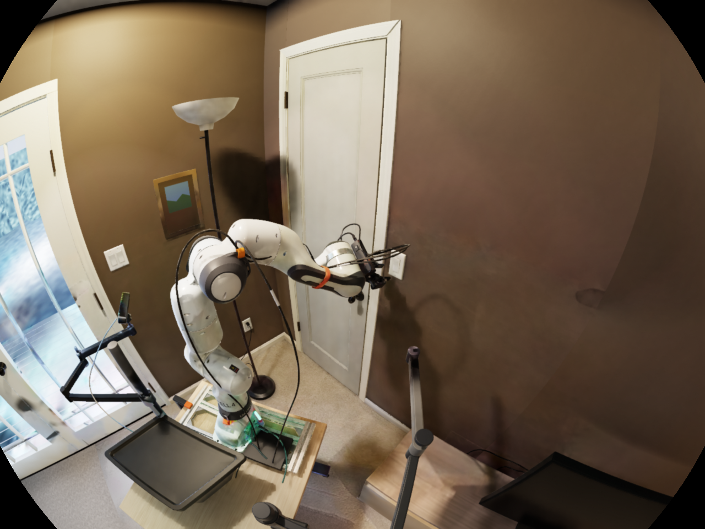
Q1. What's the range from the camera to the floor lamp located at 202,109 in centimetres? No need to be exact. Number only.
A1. 78

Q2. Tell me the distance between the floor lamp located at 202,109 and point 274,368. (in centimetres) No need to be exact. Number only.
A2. 180

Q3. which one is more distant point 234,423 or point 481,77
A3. point 234,423

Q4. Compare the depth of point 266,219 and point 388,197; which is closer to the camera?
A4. point 388,197

